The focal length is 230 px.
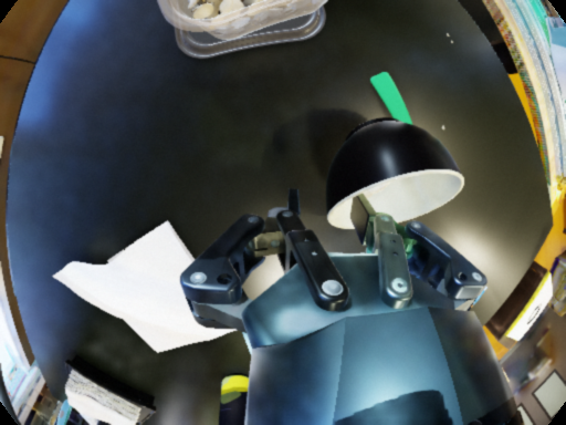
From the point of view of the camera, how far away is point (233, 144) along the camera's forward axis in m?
0.199

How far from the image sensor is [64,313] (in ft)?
0.849

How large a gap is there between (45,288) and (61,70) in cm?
34.4

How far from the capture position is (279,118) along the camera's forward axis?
0.194 meters

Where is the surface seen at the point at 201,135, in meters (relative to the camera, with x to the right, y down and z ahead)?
(-0.073, -0.069, 0.193)

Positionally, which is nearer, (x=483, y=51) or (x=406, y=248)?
(x=406, y=248)

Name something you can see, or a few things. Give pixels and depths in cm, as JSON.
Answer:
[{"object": "bowl", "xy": [423, 172], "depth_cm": 11.2}, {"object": "white napkin", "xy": [152, 278], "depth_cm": 23.2}, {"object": "green spoon", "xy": [383, 79], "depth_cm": 18.2}, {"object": "black napkin holder", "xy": [88, 369], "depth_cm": 29.9}]

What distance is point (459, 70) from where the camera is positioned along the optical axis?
18.2 centimetres

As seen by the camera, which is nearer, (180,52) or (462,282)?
(462,282)

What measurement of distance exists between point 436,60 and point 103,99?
35.1 cm

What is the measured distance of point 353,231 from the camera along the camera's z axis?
0.240 meters

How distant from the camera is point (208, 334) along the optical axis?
0.877ft

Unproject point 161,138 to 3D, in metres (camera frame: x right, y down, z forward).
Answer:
(-0.112, -0.068, 0.190)

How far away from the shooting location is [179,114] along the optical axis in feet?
0.604

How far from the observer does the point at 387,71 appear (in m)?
0.183

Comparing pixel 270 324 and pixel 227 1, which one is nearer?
pixel 270 324

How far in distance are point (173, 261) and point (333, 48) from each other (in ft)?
0.873

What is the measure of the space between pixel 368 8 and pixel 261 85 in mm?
140
